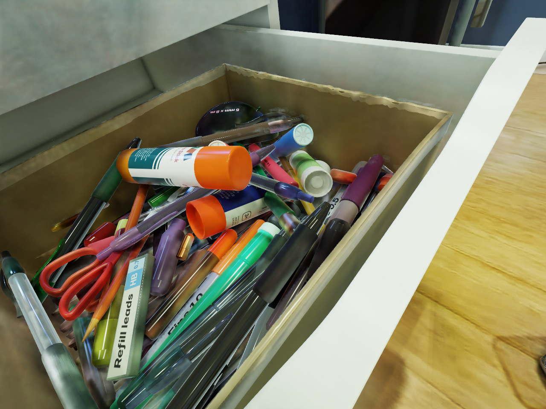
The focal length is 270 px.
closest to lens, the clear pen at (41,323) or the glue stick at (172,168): the clear pen
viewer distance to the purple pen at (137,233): 175 millimeters
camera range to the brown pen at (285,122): 216 millimeters
